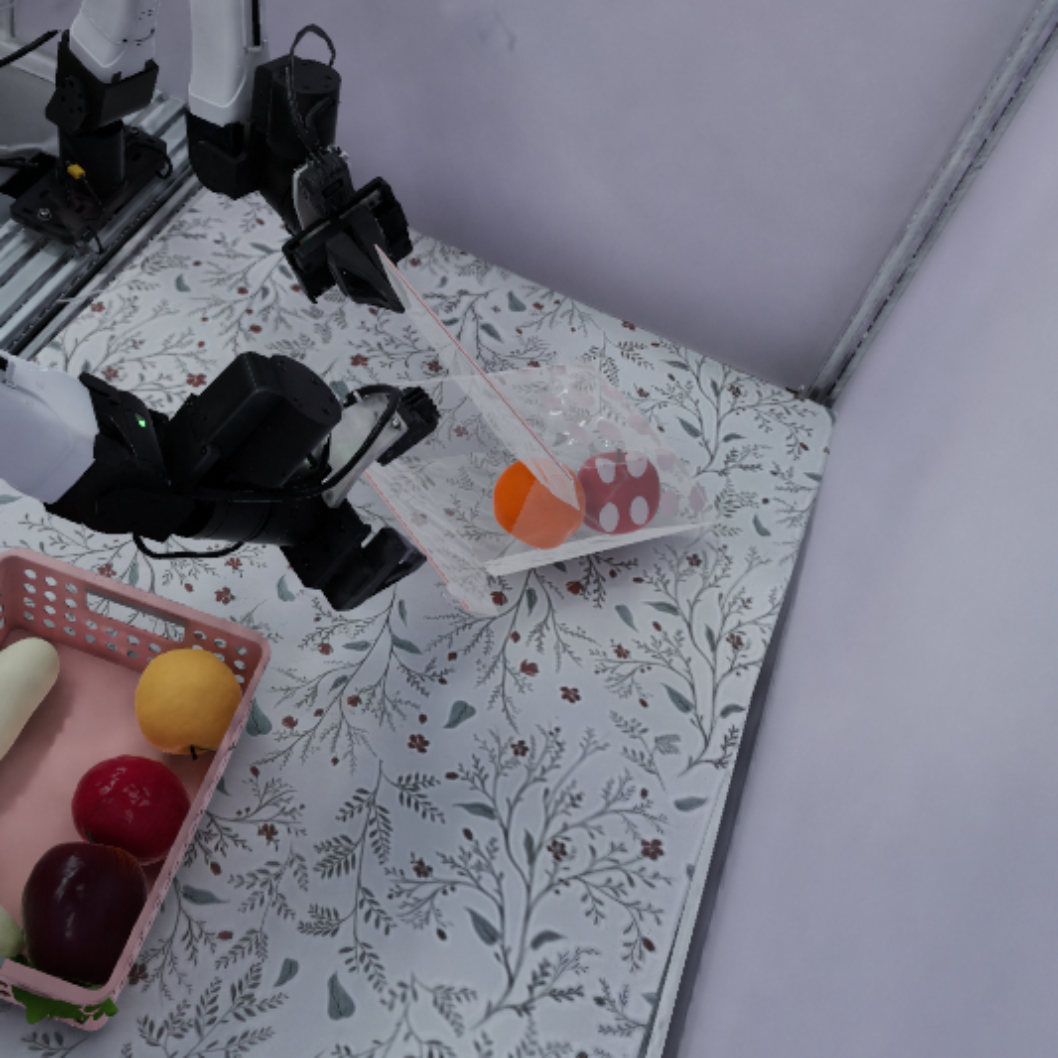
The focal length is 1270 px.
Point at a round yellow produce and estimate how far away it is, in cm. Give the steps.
Pixel: (201, 701)
Opposite edges: (160, 749), (210, 651)
Size in pixels = √((210 − 160)² + (749 − 651)²) = 110 px
Real size ≈ 7.8 cm
Depth = focal length × real size / size in pixels = 1270 × 7.8 / 110 = 90.1 cm
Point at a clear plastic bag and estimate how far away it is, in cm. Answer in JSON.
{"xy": [570, 519], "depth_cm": 101.0}
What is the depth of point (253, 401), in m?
0.733
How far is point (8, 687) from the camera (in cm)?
87.7
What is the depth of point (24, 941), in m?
0.794
